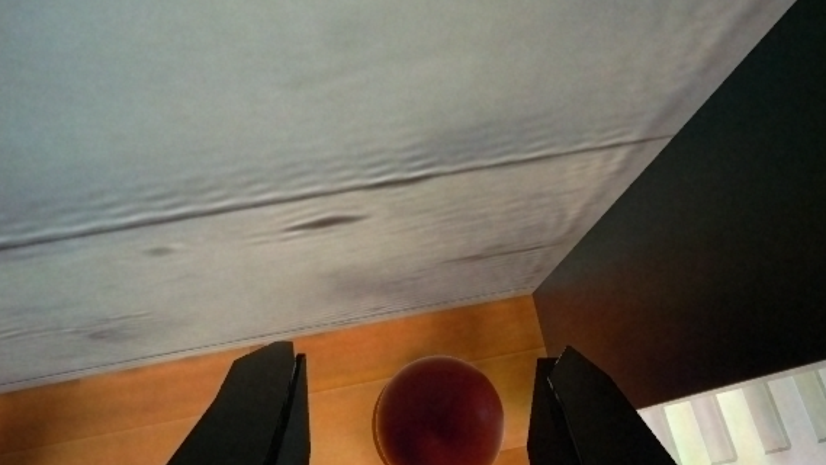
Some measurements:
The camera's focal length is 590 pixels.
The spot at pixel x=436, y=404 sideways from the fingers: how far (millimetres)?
4 mm right
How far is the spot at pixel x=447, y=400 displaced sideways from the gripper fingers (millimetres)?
6 mm right
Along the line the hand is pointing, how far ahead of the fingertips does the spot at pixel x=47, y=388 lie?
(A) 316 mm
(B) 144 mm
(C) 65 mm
C
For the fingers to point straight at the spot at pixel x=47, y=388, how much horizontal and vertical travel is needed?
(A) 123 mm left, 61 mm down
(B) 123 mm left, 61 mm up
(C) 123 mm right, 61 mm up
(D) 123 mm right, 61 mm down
A
